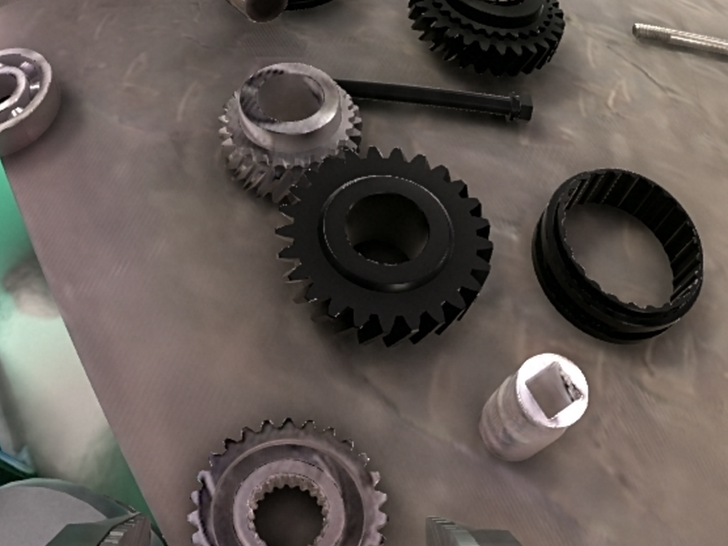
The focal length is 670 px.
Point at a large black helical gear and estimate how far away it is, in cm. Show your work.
Pixel: (419, 210)
Opposite edges: (298, 204), (478, 294)
Size in the image = sqrt((478 - 298)**2 + (294 - 204)**2) = 201 px
Actual size ~ 6.3 cm
Depth = focal length * actual size / size in the image = 670 * 6.3 / 201 = 21.0 cm
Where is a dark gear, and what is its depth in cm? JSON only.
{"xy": [511, 47], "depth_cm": 25.1}
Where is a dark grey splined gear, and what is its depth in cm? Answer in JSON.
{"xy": [354, 517], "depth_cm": 19.1}
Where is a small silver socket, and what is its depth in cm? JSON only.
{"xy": [541, 382], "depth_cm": 19.8}
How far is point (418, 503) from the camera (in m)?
0.204
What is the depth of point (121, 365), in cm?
22.1
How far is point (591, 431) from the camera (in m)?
0.213
